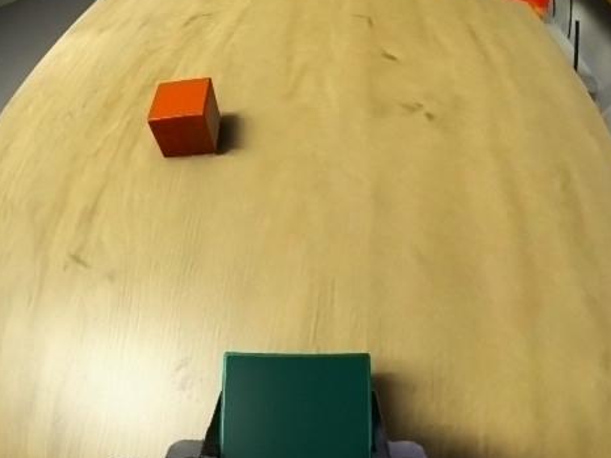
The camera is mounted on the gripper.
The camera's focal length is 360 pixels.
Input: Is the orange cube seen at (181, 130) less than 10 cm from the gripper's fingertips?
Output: No.
